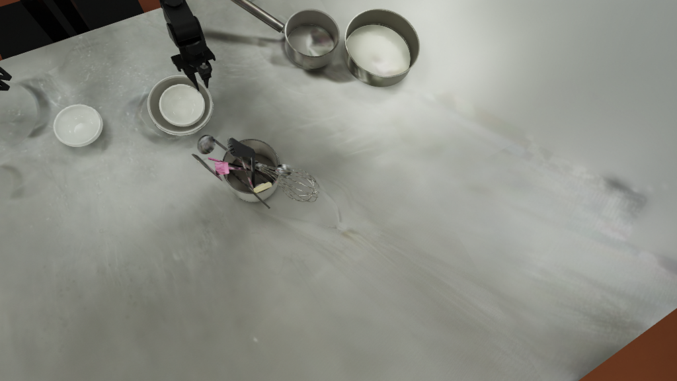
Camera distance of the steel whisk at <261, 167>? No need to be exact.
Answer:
1.2m
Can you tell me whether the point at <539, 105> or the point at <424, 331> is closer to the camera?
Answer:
the point at <424, 331>
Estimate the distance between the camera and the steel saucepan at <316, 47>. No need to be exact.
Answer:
1.4m
